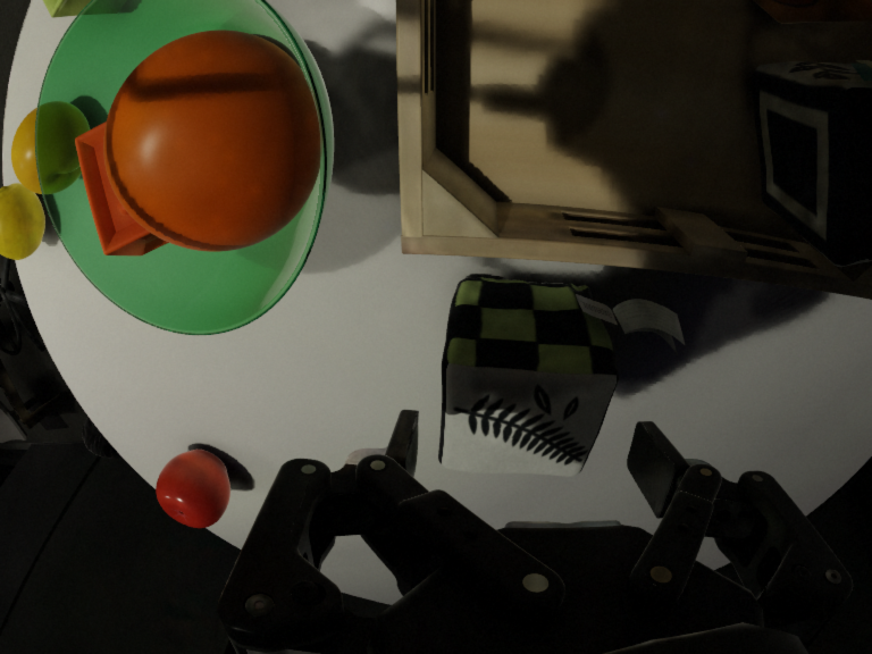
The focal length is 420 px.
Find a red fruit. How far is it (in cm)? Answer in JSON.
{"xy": [193, 501], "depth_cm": 31.3}
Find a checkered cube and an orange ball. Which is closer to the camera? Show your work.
Checkered cube: pixel (500, 370), depth ≈ 16.7 cm
Orange ball: pixel (203, 119), depth ≈ 8.0 cm
Compare the depths: 8.0 < 16.7
Closer: orange ball
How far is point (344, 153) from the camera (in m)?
0.197
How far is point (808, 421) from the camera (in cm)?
27.7
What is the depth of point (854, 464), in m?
0.316
